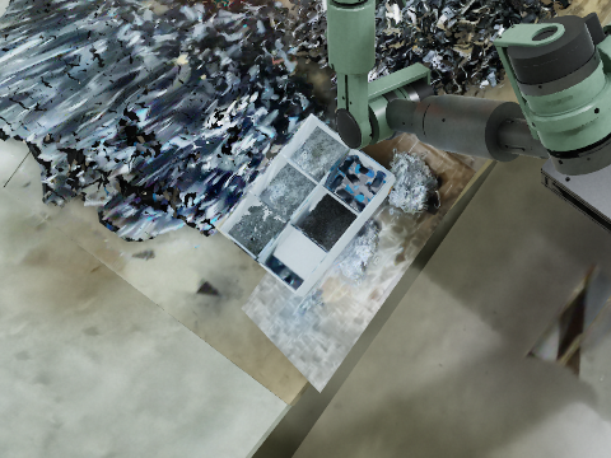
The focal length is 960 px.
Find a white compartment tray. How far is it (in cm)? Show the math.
Pixel: (297, 272)
Endpoints: (267, 170), (351, 239)
Size in the image = sqrt((351 - 267)^2 + (239 - 170)^2) = 109 px
Physical size ≈ 18.1 cm
Depth = focal length * physical size / size in the image = 960 * 18.1 / 109 = 159.4 cm
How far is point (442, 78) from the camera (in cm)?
153.9
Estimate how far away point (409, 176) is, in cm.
151.5
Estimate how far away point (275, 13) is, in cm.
162.4
